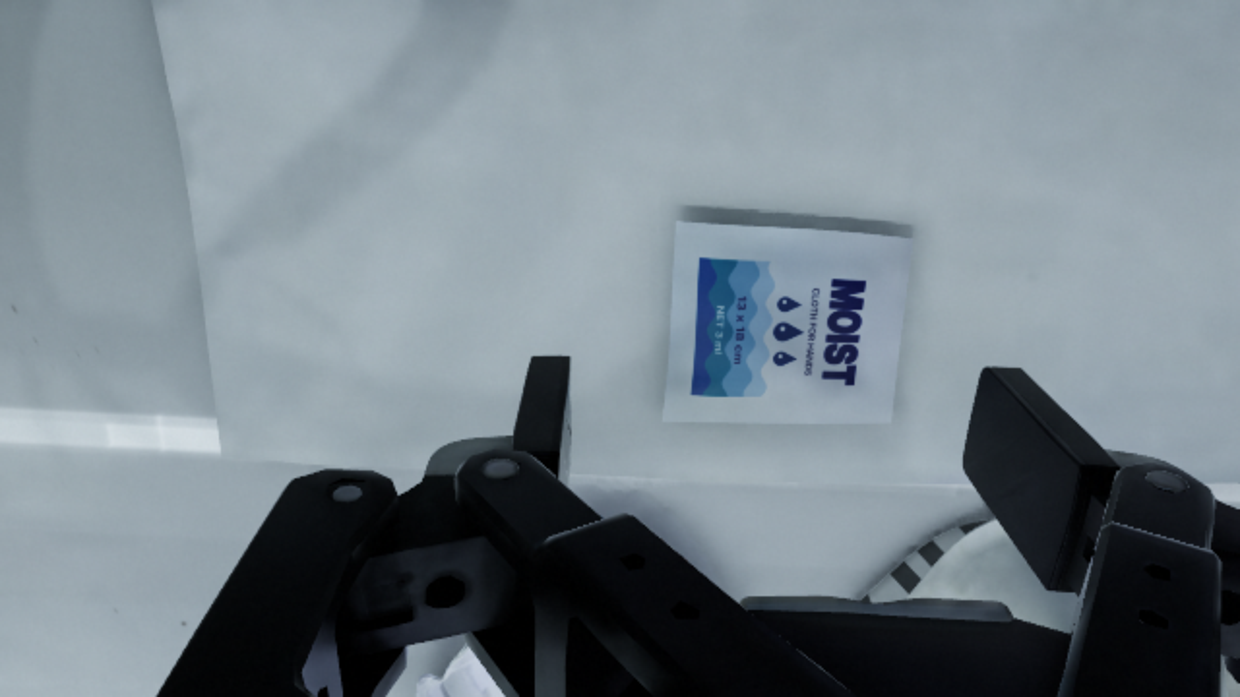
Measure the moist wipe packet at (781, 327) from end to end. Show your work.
Actual size: about 5.8 cm
Edges: (670, 320), (900, 336)
Apparent size = sqrt((900 - 670)^2 + (336 - 320)^2) = 231 px
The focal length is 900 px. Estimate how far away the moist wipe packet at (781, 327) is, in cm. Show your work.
Distance from the camera = focal length * actual size / apparent size = 900 * 5.8 / 231 = 22.6 cm
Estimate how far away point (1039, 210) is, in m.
0.218
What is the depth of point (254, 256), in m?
0.221
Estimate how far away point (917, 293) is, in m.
0.226
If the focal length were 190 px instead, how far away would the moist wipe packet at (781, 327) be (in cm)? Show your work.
Distance from the camera = focal length * actual size / apparent size = 190 * 5.8 / 231 = 4.8 cm
